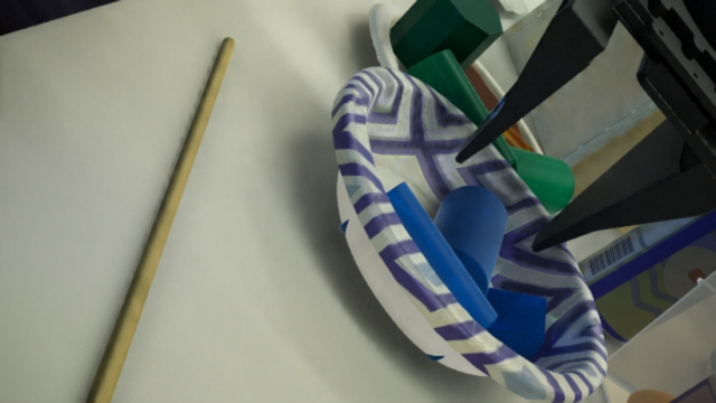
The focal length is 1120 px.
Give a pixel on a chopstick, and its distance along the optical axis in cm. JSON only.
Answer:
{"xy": [188, 156], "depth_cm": 35.6}

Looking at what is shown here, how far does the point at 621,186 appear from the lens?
0.444 metres

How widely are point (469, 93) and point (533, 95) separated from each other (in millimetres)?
86

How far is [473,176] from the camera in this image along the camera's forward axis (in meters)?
0.486

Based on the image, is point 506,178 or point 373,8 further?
point 373,8

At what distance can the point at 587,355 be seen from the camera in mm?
431

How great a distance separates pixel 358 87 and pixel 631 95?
29.5cm

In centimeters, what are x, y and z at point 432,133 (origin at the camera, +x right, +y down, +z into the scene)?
(3.1, -2.9, 47.4)

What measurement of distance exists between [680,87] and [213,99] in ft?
0.549

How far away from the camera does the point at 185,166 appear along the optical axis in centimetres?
35.1

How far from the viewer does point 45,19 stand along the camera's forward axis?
173.7 cm

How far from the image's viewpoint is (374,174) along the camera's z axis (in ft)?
1.238

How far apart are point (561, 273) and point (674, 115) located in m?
0.094

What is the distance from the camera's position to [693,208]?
423mm

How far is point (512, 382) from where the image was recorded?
0.376m

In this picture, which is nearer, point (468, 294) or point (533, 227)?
point (468, 294)

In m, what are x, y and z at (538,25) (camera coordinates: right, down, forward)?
(0.119, -0.116, 0.740)

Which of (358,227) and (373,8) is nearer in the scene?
(358,227)
